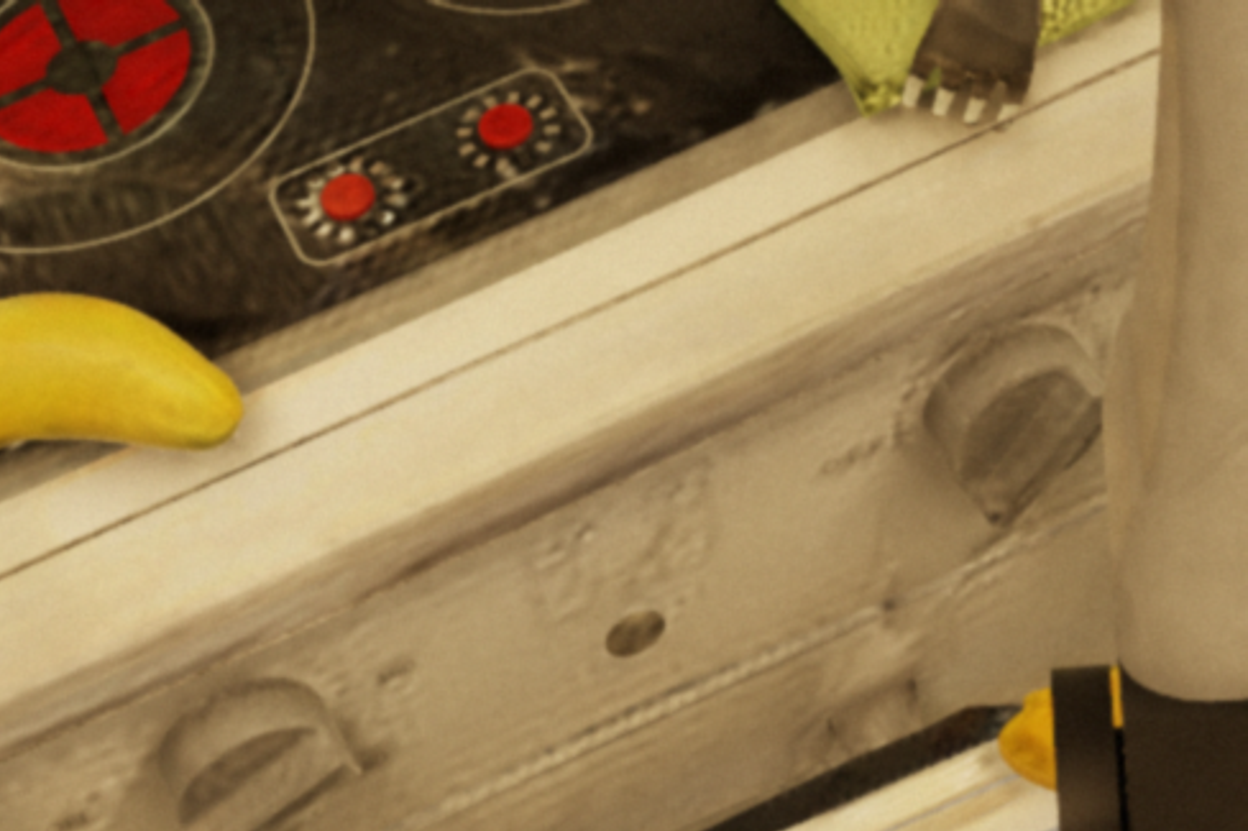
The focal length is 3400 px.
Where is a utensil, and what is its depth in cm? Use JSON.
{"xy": [980, 29], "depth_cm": 71.2}
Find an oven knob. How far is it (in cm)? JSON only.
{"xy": [996, 415], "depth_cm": 72.5}
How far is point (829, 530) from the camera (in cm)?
75.9
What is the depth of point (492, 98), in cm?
73.6
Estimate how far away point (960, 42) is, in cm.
71.1
